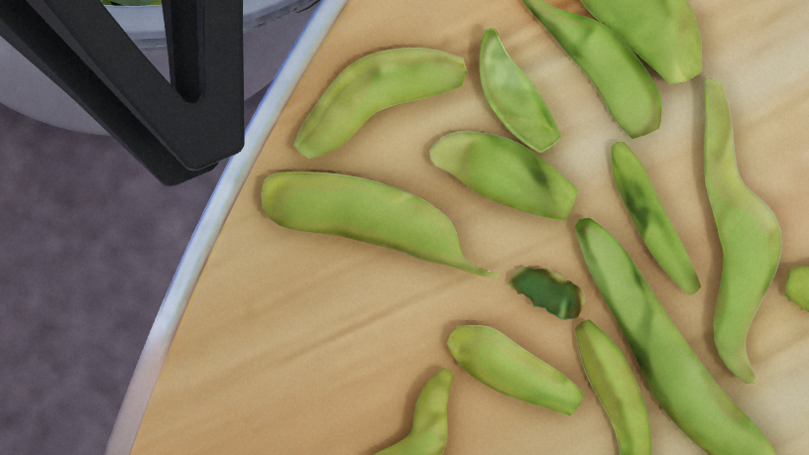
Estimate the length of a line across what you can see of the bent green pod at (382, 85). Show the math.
Physical size ≈ 4.6 cm
Edges: (301, 127), (448, 53)
Apparent size = √((448 - 301)² + (127 - 53)²) = 165 px
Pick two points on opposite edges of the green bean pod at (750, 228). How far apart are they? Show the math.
Physical size ≈ 1.8 cm
Edges: (717, 231), (780, 227)
Apparent size = √((780 - 717)² + (231 - 227)²) = 63 px
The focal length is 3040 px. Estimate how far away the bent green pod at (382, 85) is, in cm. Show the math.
Distance from the camera = focal length × physical size / apparent size = 3040 × 4.6 / 165 = 84.8 cm
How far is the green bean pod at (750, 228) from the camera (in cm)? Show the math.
Distance from the camera = focal length × physical size / apparent size = 3040 × 1.8 / 63 = 86.9 cm
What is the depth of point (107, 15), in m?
0.71
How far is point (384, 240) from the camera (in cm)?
83.3
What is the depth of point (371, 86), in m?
0.84
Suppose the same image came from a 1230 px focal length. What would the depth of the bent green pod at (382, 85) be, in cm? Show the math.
Distance from the camera = focal length × physical size / apparent size = 1230 × 4.6 / 165 = 34.3 cm
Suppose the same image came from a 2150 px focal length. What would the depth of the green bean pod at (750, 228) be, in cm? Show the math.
Distance from the camera = focal length × physical size / apparent size = 2150 × 1.8 / 63 = 61.4 cm
